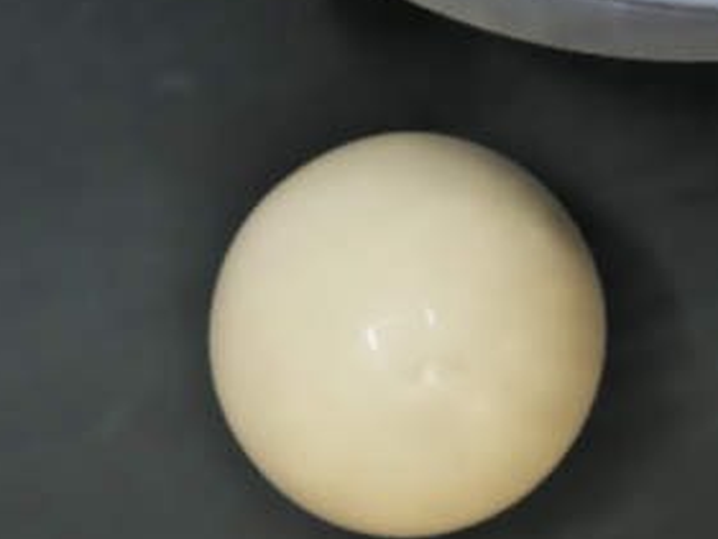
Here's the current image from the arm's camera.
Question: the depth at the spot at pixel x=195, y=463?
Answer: 12.0 centimetres

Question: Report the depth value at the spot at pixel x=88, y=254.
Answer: 12.0 centimetres

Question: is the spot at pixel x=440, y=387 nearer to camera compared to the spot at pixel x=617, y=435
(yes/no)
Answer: yes

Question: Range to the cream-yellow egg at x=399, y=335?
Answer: 8.5 centimetres

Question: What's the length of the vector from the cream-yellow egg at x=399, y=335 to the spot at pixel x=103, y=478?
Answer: 5.1 centimetres

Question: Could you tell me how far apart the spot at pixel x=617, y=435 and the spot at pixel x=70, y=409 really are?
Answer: 6.2 centimetres

